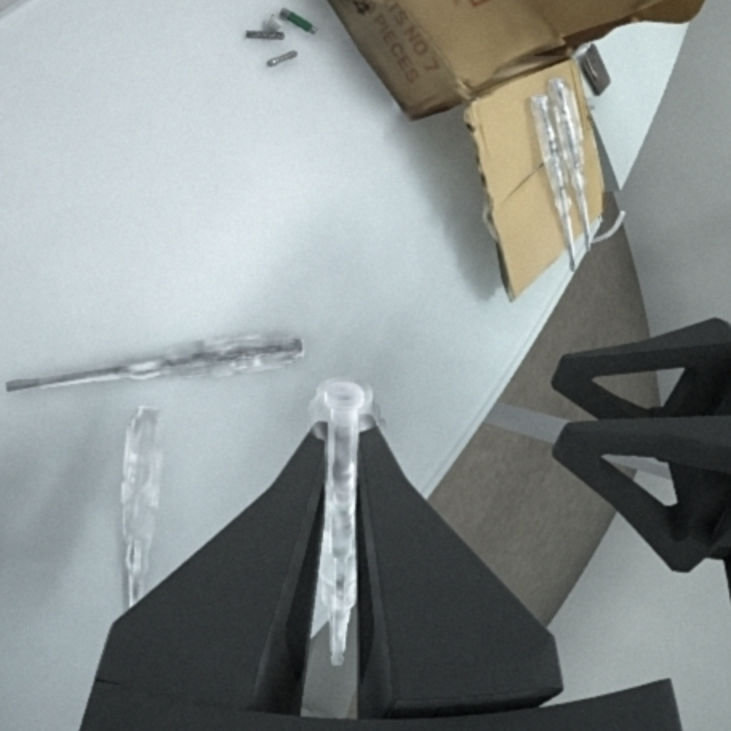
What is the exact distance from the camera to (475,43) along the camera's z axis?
0.196m

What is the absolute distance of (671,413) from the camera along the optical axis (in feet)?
0.531

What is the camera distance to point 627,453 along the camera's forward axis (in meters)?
0.126

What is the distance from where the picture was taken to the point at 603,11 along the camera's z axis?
0.158m

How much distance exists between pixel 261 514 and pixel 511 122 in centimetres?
27.9

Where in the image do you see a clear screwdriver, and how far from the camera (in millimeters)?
(234,357), 205 millimeters

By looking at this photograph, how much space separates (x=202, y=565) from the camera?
5.5 centimetres

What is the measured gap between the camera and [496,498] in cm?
167.0

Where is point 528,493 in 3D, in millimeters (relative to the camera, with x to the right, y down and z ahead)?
(706, 539, 1816)

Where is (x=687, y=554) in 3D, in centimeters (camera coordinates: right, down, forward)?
(11.8, 6.6, 12.7)

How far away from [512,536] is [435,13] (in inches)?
77.00

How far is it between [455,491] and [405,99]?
142.5 cm

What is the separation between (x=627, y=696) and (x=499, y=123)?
0.284 meters

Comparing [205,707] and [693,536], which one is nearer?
[205,707]

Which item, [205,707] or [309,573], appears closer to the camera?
[205,707]

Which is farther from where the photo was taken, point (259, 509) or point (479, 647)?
point (259, 509)

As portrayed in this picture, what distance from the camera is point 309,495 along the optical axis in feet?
0.251

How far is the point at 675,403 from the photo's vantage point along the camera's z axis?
0.160 meters
